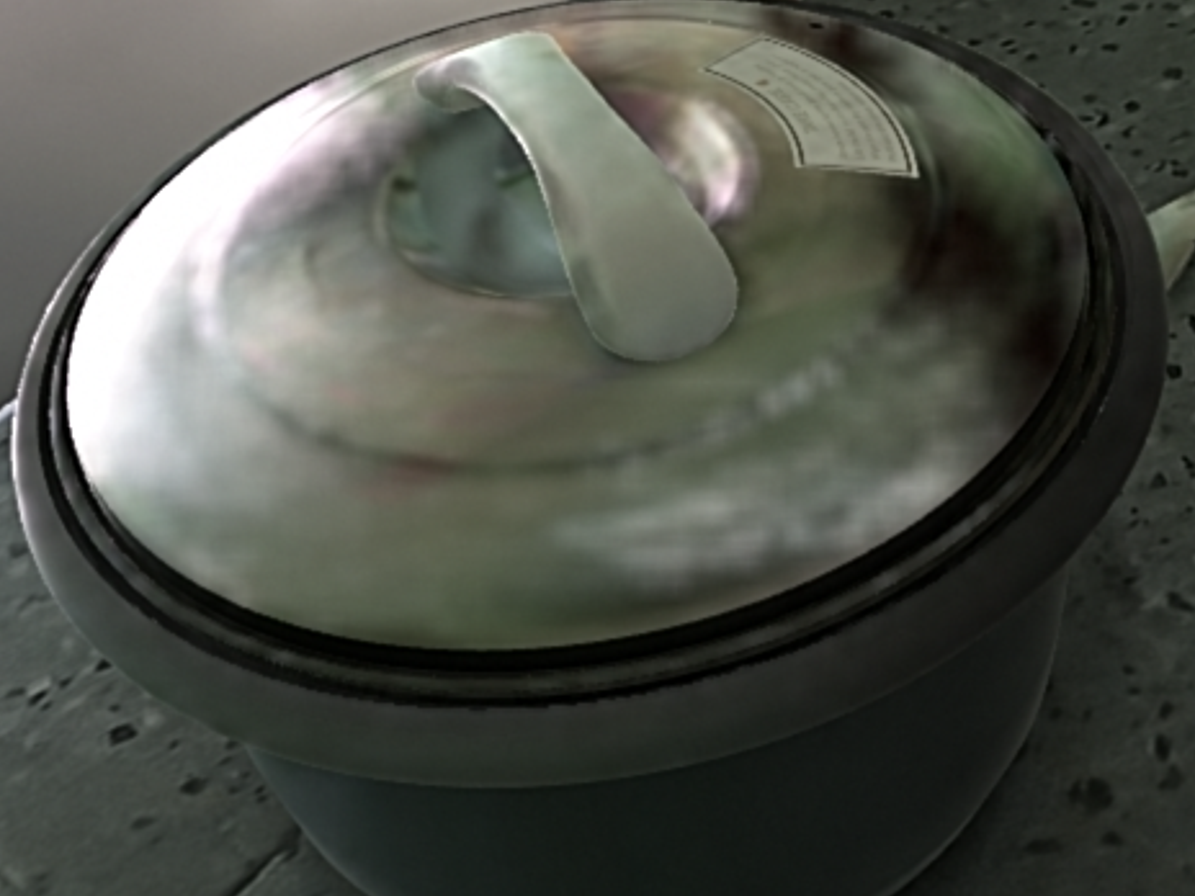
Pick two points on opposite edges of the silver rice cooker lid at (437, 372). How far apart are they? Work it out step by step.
True size ≈ 27.5 cm
Edge pixels: (54, 449), (1107, 239)
Size in pixels = √((1107 - 54)² + (449 - 239)²) = 1074 px
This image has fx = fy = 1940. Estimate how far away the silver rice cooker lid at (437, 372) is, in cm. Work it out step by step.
Distance from the camera = focal length × true size / size in pixels = 1940 × 27.5 / 1074 = 49.7 cm
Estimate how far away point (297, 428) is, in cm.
46.1
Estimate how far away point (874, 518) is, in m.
0.444
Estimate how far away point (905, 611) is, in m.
0.434
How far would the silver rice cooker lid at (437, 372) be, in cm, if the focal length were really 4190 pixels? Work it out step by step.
Distance from the camera = focal length × true size / size in pixels = 4190 × 27.5 / 1074 = 107.3 cm
